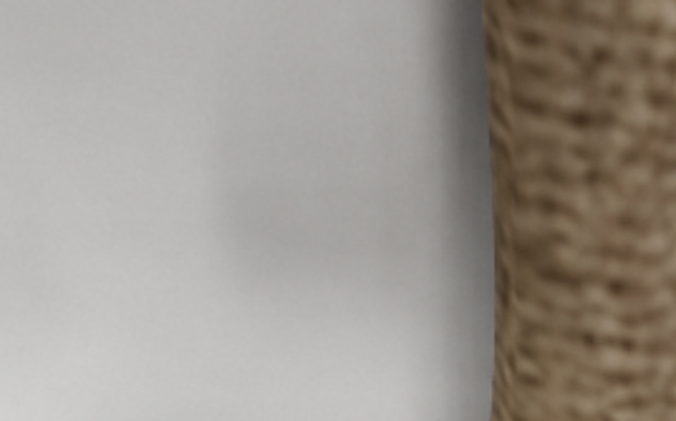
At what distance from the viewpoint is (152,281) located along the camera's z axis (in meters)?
0.115

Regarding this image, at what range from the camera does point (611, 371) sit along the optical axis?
102 mm

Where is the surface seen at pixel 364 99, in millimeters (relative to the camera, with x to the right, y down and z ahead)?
(2, -9, 105)

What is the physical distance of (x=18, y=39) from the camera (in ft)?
0.337

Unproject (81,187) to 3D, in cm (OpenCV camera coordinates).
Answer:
(-2.0, -0.2, 11.0)

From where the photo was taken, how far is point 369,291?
115mm

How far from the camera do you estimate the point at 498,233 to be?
105 millimetres

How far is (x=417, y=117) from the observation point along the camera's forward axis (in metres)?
0.106

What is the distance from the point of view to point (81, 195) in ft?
0.361

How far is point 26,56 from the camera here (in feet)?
0.340

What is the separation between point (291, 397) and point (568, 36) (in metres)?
0.047

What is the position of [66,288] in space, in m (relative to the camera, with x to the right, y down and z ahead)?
(-0.022, 0.006, 0.115)

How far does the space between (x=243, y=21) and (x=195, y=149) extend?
0.012m

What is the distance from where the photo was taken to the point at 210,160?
0.108 meters

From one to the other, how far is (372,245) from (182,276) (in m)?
0.016
